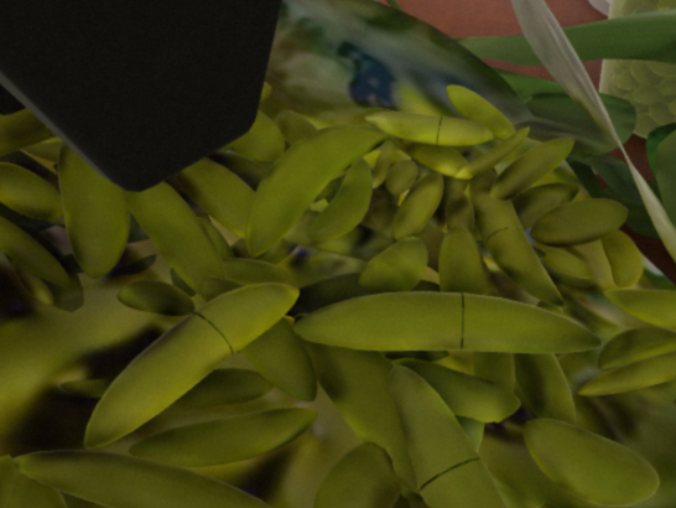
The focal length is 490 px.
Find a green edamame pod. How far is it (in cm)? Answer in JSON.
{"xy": [355, 320], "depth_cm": 8.3}
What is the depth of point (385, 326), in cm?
8.3
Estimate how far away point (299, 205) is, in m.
0.102
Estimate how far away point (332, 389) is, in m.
0.078
